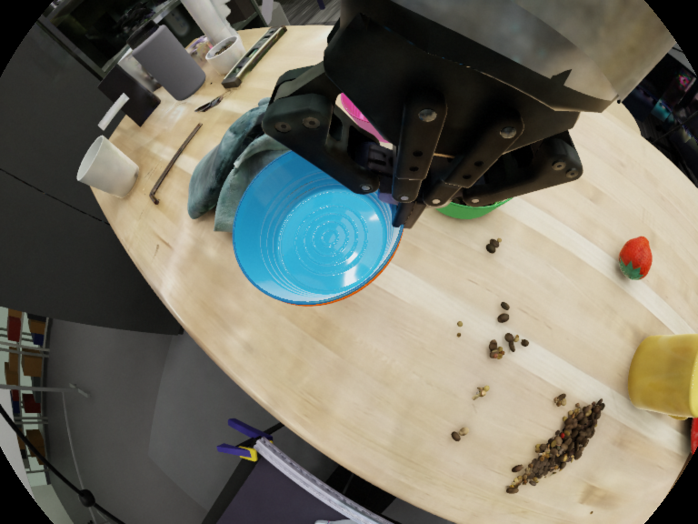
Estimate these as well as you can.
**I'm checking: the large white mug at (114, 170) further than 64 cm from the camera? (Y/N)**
N

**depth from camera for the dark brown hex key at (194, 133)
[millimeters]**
Around 400 mm.

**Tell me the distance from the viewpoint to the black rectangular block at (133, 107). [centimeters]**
Maybe 44.6 cm.

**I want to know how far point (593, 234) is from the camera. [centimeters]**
Close to 21.8 cm.

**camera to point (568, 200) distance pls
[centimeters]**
It's roughly 23.4 cm from the lens.

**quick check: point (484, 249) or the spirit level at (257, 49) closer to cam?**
The nearer one is point (484, 249).

